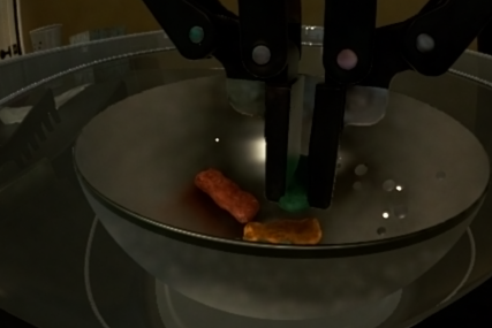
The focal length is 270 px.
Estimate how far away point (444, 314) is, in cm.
7.6
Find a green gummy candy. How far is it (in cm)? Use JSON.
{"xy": [289, 200], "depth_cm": 8.0}
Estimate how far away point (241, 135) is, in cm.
14.0
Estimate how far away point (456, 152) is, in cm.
7.2
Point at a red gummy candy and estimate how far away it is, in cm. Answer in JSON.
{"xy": [220, 193], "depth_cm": 11.3}
